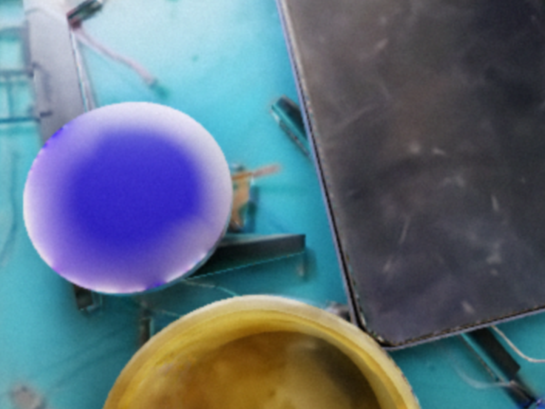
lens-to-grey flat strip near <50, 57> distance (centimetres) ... 16.5
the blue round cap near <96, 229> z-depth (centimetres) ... 14.0
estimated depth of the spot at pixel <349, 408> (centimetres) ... 14.3
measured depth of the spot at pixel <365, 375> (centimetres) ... 14.2
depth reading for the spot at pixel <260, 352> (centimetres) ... 14.3
